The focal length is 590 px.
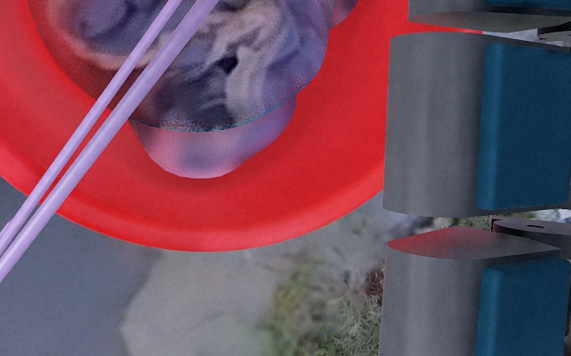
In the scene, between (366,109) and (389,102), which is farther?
(366,109)

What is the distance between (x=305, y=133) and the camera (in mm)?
450

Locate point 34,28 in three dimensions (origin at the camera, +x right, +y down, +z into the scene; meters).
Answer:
(-0.221, -0.132, 0.519)

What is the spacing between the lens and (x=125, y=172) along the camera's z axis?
386 mm

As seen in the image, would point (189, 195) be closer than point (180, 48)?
No

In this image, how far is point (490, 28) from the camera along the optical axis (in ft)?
0.363

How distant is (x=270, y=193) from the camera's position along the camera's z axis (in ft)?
1.270

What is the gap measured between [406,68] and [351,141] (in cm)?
33.0

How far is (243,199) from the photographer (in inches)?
15.00

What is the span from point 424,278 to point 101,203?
0.868ft

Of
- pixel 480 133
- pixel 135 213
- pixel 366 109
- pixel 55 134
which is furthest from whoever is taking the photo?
pixel 366 109

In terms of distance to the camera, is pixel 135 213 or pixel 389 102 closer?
pixel 389 102

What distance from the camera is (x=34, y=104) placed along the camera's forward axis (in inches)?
15.00

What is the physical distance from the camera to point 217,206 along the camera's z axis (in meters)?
0.369

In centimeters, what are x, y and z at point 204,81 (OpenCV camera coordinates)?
(-5.7, -6.8, 41.3)

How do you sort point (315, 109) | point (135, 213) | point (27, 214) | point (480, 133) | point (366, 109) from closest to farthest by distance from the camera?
1. point (480, 133)
2. point (27, 214)
3. point (135, 213)
4. point (366, 109)
5. point (315, 109)

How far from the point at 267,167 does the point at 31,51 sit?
21.6 centimetres

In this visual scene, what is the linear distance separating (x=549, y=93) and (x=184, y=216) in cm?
28.1

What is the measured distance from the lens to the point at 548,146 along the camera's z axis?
84mm

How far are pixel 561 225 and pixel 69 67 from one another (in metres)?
0.351

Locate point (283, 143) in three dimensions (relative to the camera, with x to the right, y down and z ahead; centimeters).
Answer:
(-0.2, -2.6, 45.4)

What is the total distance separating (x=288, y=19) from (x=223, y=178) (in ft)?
0.402

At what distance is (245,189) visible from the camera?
397 millimetres
